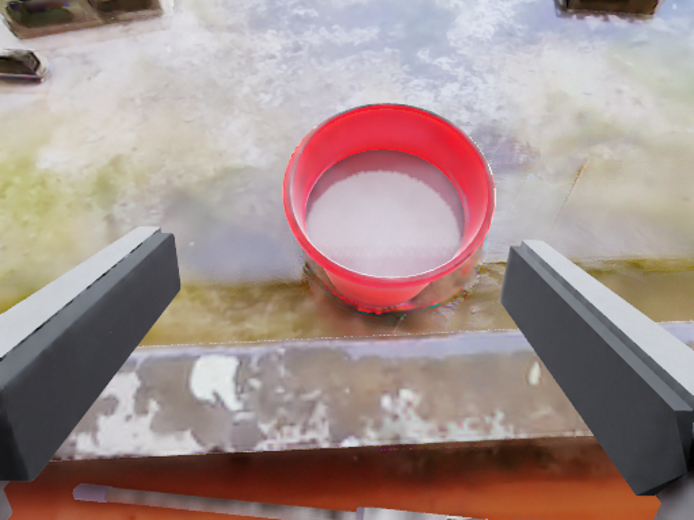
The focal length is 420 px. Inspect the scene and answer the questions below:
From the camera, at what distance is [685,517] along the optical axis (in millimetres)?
43

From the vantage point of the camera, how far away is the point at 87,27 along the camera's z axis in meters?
1.105

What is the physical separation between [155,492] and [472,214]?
671 millimetres

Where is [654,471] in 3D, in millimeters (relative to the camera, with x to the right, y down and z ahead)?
(32, 22, 44)

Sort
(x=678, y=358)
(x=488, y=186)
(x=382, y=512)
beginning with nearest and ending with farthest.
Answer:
(x=678, y=358) → (x=488, y=186) → (x=382, y=512)

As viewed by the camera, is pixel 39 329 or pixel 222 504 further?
pixel 222 504

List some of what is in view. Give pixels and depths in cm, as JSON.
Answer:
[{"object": "red bucket", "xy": [347, 203], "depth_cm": 69.9}, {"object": "long metal rod", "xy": [153, 497], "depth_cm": 66.6}]

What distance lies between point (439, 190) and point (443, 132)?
95 mm

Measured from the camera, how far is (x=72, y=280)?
5.9 centimetres

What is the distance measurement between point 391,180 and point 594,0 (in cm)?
84.8

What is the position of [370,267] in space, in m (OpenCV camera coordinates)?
(0.037, 0.012, 0.655)

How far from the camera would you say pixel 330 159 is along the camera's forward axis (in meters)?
0.713

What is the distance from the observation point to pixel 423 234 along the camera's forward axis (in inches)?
26.56

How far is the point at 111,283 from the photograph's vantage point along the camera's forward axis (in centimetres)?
6.0

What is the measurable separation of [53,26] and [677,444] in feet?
4.739

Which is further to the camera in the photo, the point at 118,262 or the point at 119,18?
the point at 119,18

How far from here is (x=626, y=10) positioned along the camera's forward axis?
1.089 meters

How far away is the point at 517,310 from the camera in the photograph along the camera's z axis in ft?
0.254
